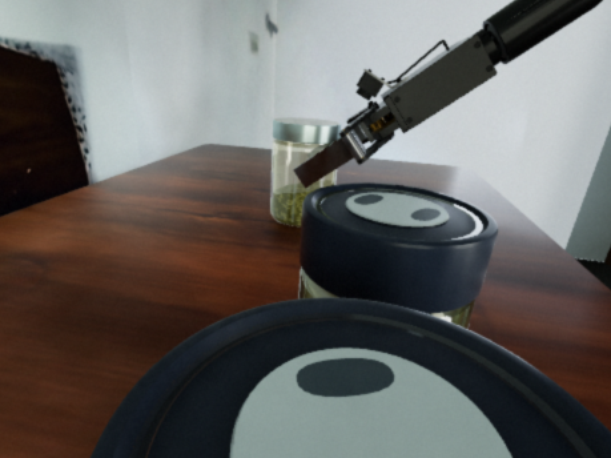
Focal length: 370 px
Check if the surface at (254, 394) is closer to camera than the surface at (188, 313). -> yes
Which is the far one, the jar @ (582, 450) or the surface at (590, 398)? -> surface at (590, 398)
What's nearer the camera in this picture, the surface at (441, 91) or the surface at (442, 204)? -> surface at (442, 204)
